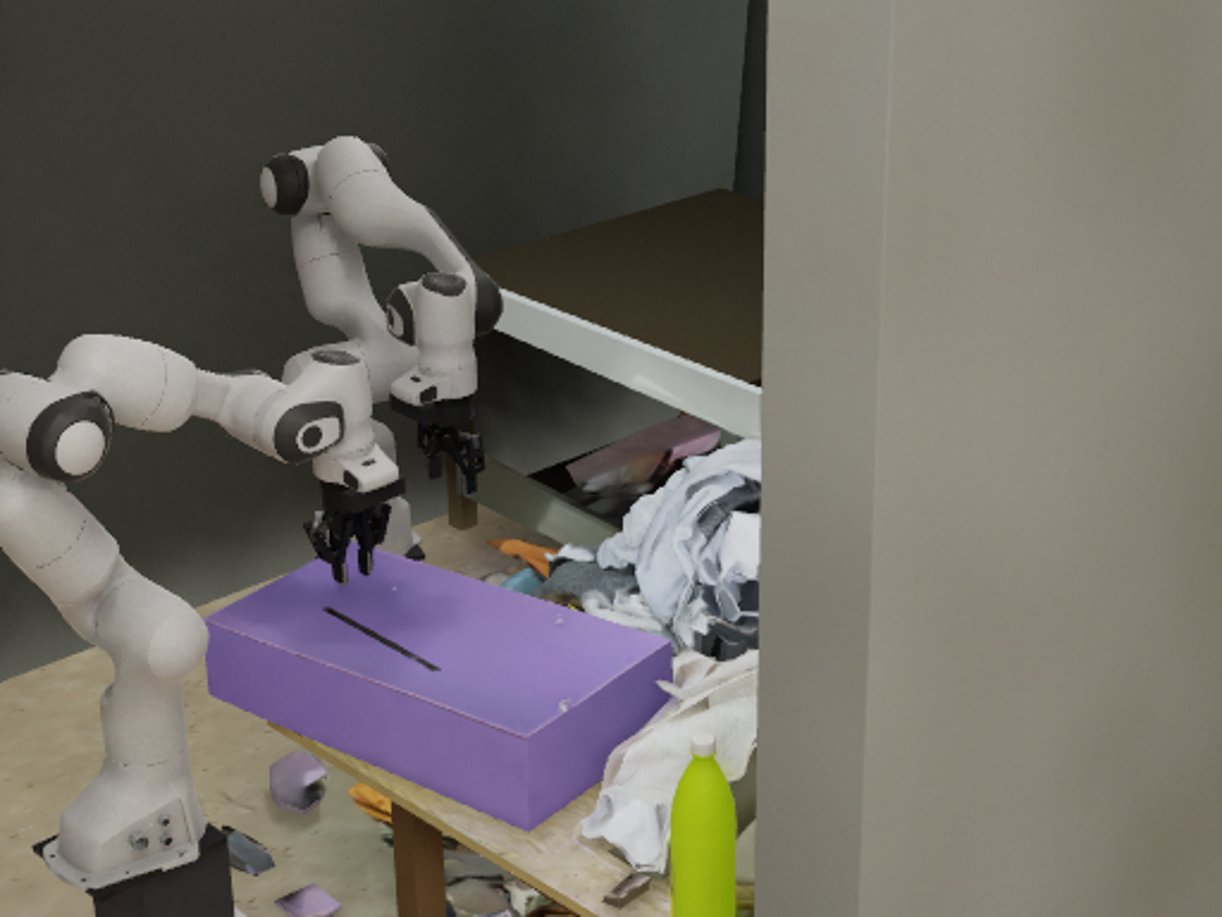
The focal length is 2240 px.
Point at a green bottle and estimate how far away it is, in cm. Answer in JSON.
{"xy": [698, 865], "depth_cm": 278.9}
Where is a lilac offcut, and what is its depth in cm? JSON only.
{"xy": [294, 903], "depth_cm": 416.4}
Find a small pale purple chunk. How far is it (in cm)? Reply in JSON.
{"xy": [309, 782], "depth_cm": 443.4}
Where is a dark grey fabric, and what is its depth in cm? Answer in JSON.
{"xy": [585, 581], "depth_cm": 368.2}
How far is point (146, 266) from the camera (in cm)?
489.6
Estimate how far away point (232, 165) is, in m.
4.97
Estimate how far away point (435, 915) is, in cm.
342.8
